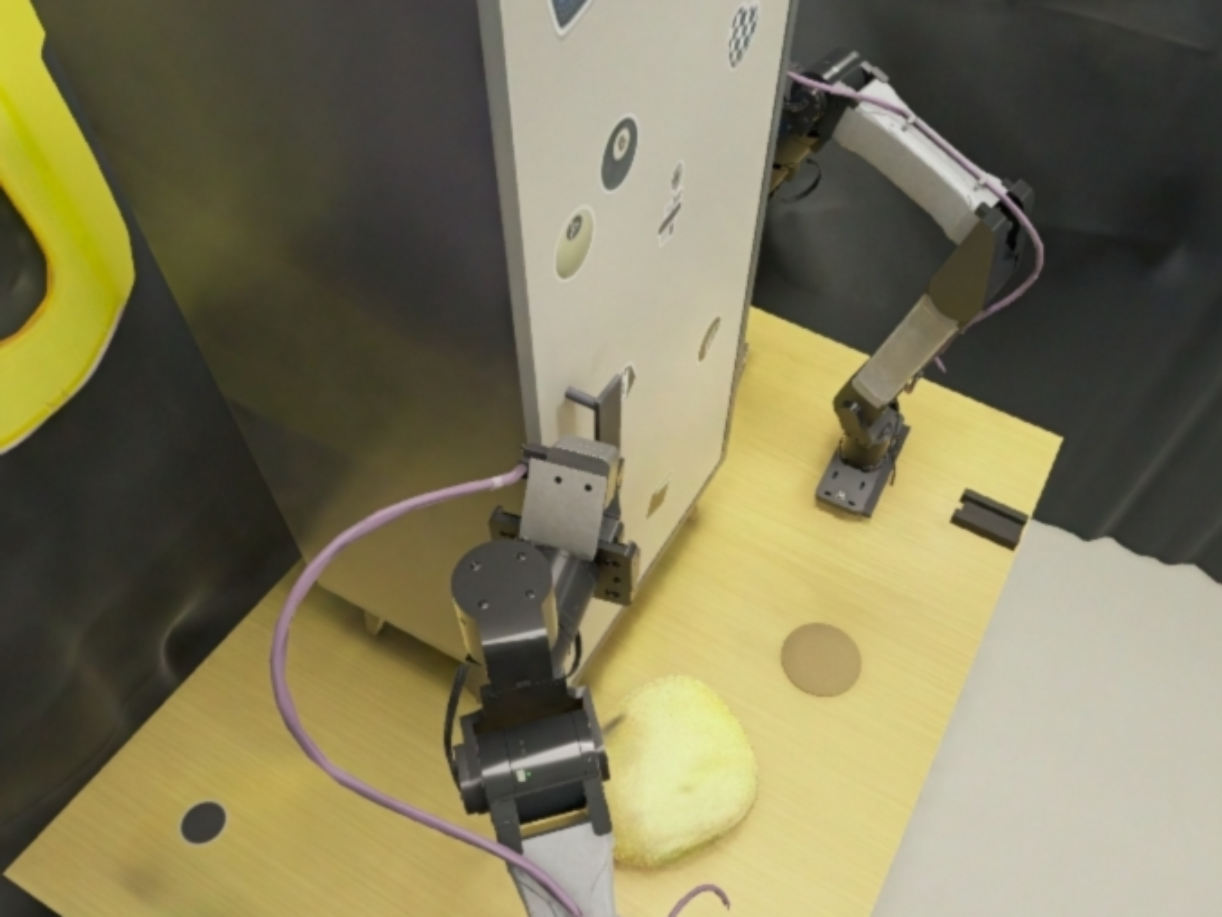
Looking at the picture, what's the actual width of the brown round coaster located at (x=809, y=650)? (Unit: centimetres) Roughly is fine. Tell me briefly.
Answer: Probably around 10 cm.
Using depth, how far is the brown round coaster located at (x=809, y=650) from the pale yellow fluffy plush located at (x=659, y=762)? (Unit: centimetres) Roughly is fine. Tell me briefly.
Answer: 30 cm
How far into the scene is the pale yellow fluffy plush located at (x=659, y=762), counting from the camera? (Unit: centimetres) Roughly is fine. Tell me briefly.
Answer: Close to 99 cm.
